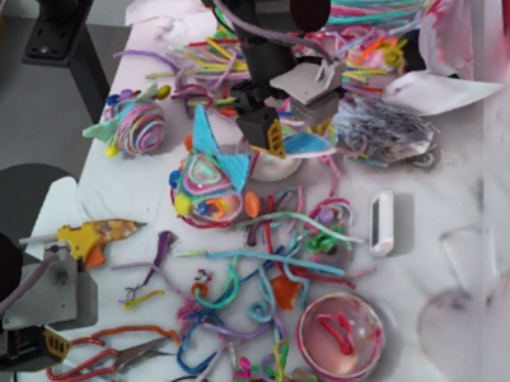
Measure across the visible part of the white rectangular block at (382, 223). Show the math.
Physical span ≈ 8.9 cm
Edge pixels: (382, 188), (382, 255)
Span in pixels = 255 − 188 = 67 px
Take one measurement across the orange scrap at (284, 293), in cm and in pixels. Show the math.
Physical span ≈ 3.2 cm
Edge pixels: (272, 289), (296, 297)
Span in pixels = √((296 − 272)² + (297 − 289)²) = 25 px
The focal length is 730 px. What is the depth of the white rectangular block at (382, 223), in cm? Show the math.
Depth = focal length × physical span / span in pixels = 730 × 8.9 / 67 = 97.0 cm
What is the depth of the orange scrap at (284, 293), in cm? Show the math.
Depth = focal length × physical span / span in pixels = 730 × 3.2 / 25 = 93.4 cm
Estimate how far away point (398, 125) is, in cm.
101.4
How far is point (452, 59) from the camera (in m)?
1.013
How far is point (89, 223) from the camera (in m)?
1.008
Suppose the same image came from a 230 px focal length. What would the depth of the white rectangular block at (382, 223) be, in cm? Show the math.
Depth = focal length × physical span / span in pixels = 230 × 8.9 / 67 = 30.6 cm
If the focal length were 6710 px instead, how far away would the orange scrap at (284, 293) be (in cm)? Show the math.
Depth = focal length × physical span / span in pixels = 6710 × 3.2 / 25 = 858.9 cm
